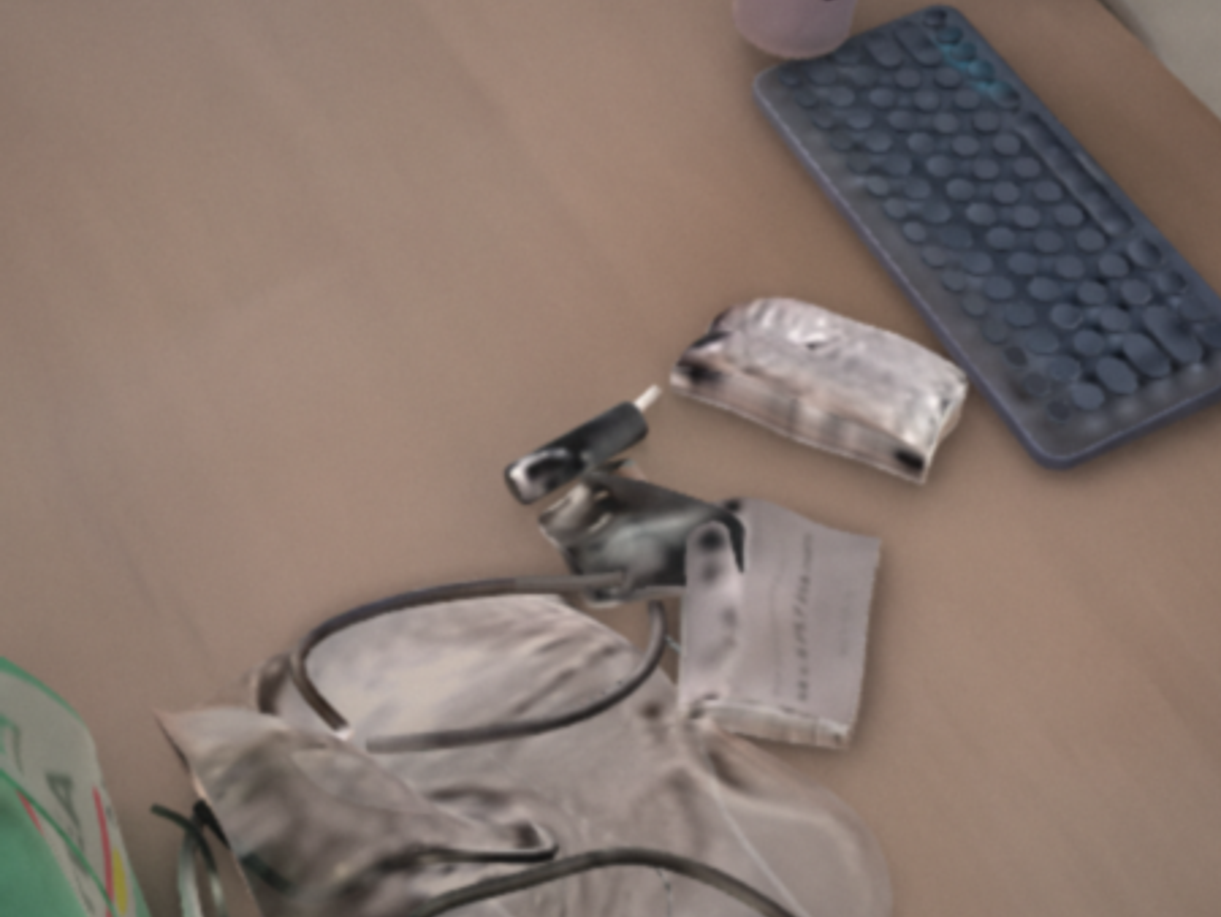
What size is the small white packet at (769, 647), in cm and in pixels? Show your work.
Real size ≈ 10.0 cm
Opposite edges: (758, 737), (788, 510)
Size in pixels = √((788 − 758)² + (737 − 510)²) = 229 px
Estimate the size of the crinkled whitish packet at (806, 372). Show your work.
Real size ≈ 12.1 cm
Opposite edges: (702, 336), (954, 425)
Size in pixels = √((954 − 702)² + (425 − 336)²) = 267 px
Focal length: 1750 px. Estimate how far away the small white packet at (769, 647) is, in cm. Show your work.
Distance from the camera = focal length × real size ÷ size in pixels = 1750 × 10.0 ÷ 229 = 76.4 cm
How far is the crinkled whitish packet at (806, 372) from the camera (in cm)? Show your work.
Distance from the camera = focal length × real size ÷ size in pixels = 1750 × 12.1 ÷ 267 = 79.3 cm
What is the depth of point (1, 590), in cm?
73.3
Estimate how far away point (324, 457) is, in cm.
78.0
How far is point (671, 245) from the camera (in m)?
0.86
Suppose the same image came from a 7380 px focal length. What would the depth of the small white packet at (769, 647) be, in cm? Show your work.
Distance from the camera = focal length × real size ÷ size in pixels = 7380 × 10.0 ÷ 229 = 322.3 cm
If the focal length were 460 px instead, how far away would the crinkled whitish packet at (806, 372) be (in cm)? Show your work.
Distance from the camera = focal length × real size ÷ size in pixels = 460 × 12.1 ÷ 267 = 20.8 cm
